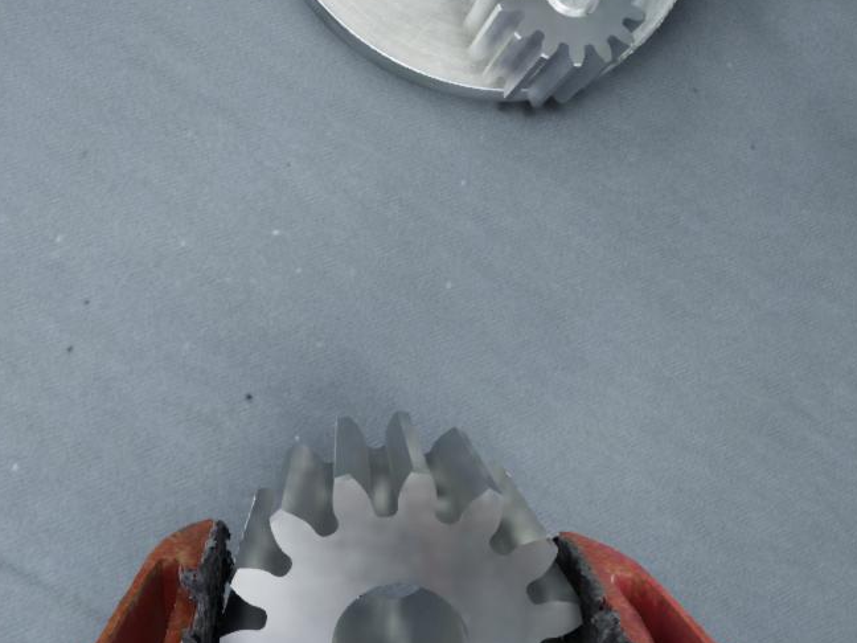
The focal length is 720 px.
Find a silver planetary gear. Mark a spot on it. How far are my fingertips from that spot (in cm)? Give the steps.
Where the fingertips would meet: at (387, 571), depth ≈ 10.0 cm
Silver planetary gear: at (486, 543), depth ≈ 8.1 cm
Forward = object depth - fingertip depth = 8.1 - 10.0 = -1.9 cm
Right of the fingertips ≈ 0.9 cm
Down from the fingertips ≈ -1.1 cm
Straight-line distance = √(forward² + right² + down²) = √((-1.9)² + 0.9² + (-1.1)²) = 2.4 cm
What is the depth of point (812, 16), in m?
0.237
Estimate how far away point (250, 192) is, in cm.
20.0
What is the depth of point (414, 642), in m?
0.095
